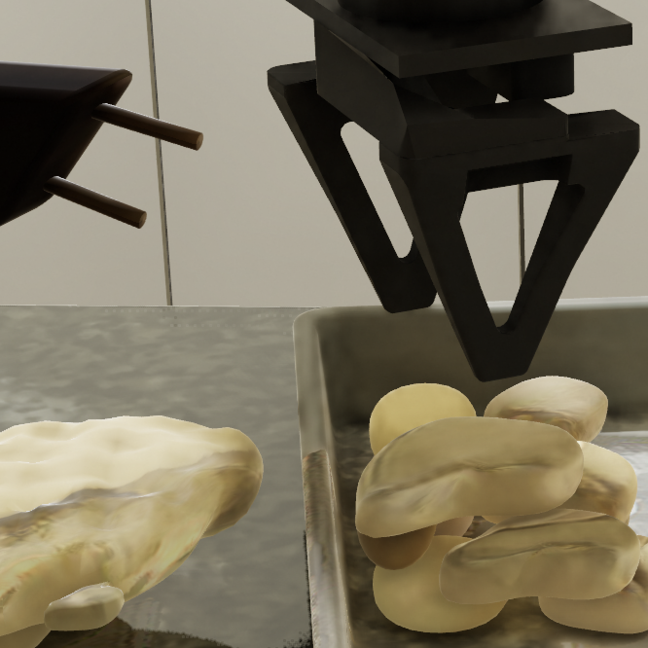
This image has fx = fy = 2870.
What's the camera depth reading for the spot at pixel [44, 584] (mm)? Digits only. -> 787
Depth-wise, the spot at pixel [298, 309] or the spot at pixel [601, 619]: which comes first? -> spot at pixel [601, 619]
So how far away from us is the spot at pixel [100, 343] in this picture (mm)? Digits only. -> 1044
